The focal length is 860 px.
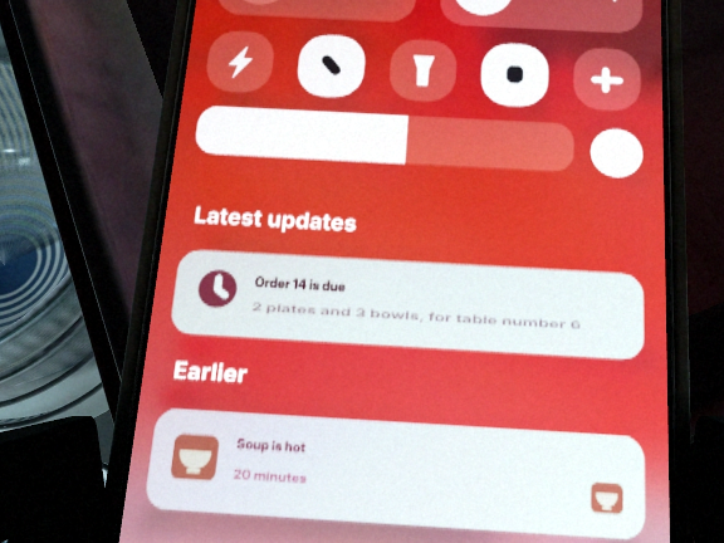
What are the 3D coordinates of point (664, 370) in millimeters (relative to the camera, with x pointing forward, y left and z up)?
(110, -40, -13)

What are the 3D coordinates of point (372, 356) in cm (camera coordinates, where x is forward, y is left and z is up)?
(11.3, -0.1, -1.1)

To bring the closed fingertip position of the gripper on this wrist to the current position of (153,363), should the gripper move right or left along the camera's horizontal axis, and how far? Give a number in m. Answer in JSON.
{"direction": "left", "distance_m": 0.032}

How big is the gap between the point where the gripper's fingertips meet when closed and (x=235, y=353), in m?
0.026

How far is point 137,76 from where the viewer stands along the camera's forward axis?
0.761 feet

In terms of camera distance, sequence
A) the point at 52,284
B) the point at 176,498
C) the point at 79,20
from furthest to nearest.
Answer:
the point at 52,284
the point at 79,20
the point at 176,498

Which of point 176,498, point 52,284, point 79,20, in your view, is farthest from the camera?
point 52,284

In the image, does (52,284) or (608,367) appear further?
(52,284)

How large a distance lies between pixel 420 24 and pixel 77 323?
11.28 inches

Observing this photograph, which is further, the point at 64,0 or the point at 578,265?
the point at 64,0

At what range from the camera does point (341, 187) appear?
12.0cm

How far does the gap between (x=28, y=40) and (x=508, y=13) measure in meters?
0.136

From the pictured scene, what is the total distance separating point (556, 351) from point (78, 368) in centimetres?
32.4

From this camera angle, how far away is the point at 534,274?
115 mm

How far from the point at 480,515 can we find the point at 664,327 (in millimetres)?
35

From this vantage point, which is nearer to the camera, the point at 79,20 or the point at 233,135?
the point at 233,135

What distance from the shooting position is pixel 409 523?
0.107 meters

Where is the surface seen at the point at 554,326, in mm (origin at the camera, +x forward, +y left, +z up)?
(113, -26, -7)

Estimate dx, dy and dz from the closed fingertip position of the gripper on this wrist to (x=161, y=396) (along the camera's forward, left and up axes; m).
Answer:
(0.004, 0.031, 0.008)

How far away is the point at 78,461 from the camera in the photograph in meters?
0.104

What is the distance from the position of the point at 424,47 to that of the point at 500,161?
0.021 m

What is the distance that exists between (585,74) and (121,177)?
0.122 m

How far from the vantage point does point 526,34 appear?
0.124 m

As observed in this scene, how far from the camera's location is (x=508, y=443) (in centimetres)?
10.9

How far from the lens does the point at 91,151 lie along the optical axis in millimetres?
202

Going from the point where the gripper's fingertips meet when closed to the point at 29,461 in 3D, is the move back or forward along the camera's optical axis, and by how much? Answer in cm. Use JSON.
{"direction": "back", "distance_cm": 1.9}

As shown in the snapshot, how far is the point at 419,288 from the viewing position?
0.378 ft
